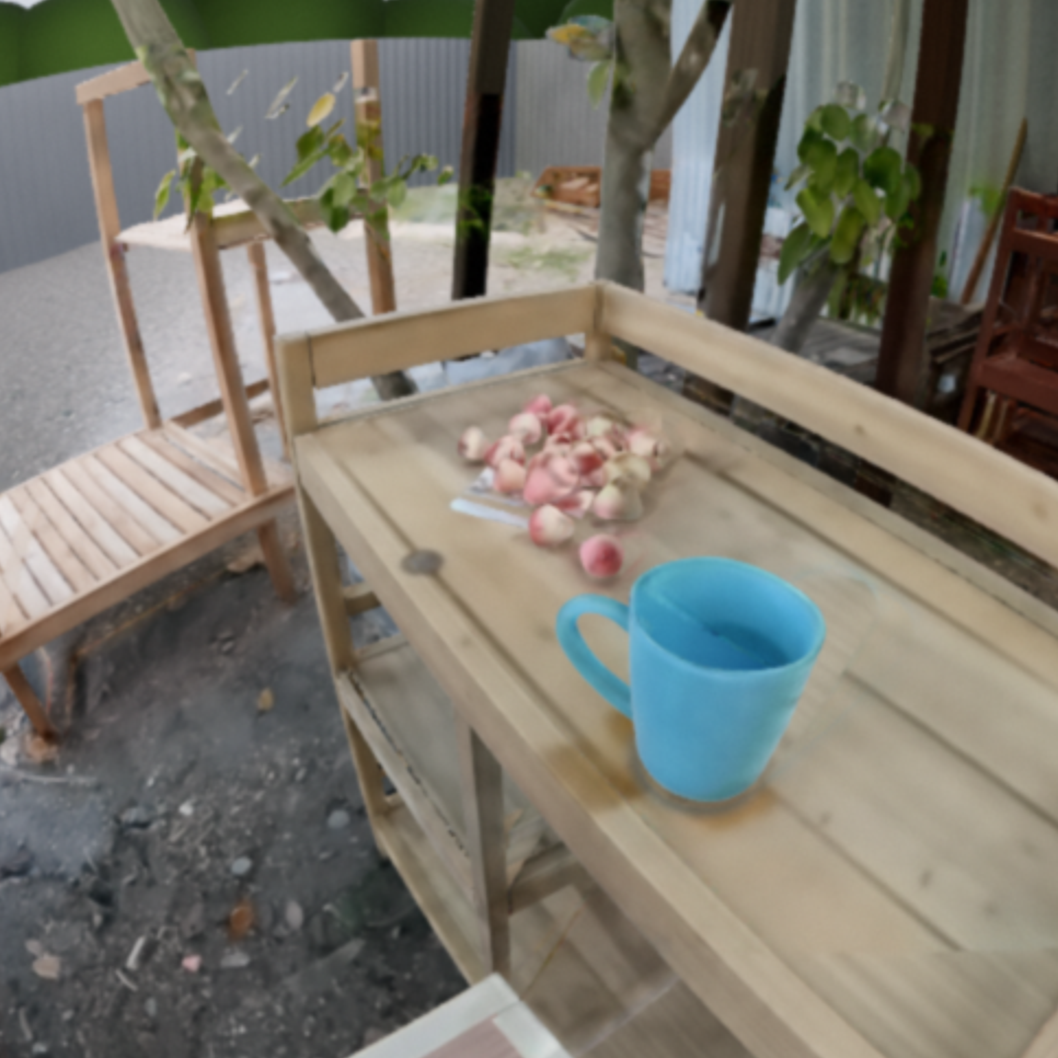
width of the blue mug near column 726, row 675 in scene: 11.3 cm.
